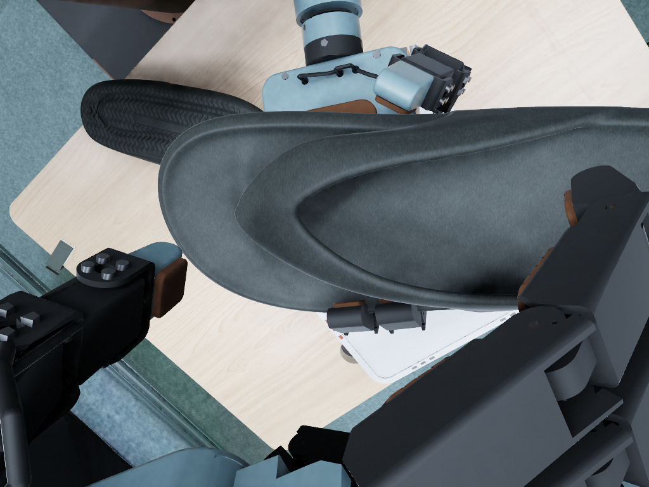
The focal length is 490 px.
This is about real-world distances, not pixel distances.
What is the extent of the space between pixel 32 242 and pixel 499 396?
159.5cm

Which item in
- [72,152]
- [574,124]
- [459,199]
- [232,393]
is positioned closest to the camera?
[574,124]

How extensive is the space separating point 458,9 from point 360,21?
0.12m

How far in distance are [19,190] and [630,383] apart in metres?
1.56

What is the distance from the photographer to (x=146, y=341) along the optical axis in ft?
5.02

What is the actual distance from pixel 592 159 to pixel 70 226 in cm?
71.1

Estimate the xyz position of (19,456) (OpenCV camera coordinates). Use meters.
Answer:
(-0.058, 0.040, 0.093)

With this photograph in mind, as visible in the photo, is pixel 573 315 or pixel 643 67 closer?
pixel 573 315

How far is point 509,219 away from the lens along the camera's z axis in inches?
9.64

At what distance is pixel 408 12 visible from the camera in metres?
0.59

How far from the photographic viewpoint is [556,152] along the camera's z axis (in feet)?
0.75

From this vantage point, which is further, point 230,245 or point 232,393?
point 232,393

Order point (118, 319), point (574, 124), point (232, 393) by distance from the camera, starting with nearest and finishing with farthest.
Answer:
point (118, 319), point (574, 124), point (232, 393)

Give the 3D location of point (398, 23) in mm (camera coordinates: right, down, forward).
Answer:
(89, -267, 594)

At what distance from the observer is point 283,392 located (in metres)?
0.83

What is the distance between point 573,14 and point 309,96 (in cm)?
41.8

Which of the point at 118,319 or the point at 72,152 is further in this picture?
the point at 72,152

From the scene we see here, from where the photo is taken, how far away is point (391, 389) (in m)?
1.54

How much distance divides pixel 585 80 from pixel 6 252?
4.955 feet

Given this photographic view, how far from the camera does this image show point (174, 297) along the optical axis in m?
0.18

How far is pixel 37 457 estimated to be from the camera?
58.51 inches

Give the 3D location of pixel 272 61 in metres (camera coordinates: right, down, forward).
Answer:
(-0.066, -0.230, 0.621)

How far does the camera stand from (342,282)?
0.749 feet
